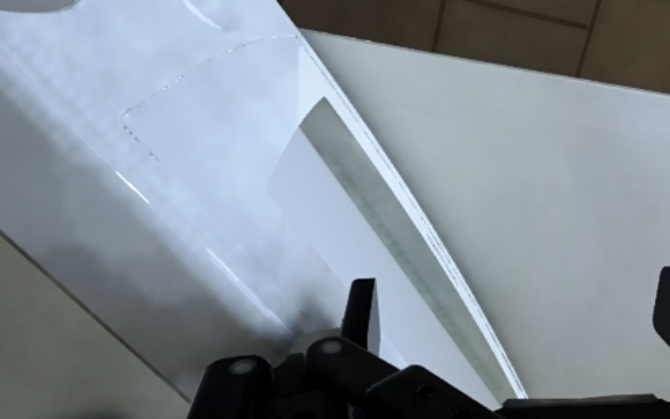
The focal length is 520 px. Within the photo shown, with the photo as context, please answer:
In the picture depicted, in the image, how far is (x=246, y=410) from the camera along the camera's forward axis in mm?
96

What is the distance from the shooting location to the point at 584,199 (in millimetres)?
424

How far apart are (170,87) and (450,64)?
27.6 centimetres

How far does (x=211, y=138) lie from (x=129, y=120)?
0.112 ft

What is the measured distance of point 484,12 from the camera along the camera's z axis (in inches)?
42.29

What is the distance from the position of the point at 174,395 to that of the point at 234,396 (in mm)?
502

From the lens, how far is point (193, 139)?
0.531 ft

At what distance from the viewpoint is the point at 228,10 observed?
27.7cm

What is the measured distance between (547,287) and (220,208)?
0.391 meters

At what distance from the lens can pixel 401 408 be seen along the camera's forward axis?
0.084 m

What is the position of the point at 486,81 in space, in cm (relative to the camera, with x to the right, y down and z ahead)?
(11.9, -9.4, 40.1)

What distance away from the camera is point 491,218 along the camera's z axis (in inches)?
17.32

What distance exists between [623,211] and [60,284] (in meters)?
0.425

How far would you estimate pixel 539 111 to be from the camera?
40.3 centimetres

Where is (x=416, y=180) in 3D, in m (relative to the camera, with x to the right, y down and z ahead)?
(0.071, -0.022, 0.436)

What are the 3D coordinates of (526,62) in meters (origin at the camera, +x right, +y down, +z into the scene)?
(0.408, -0.299, 1.096)

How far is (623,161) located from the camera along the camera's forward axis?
1.339ft
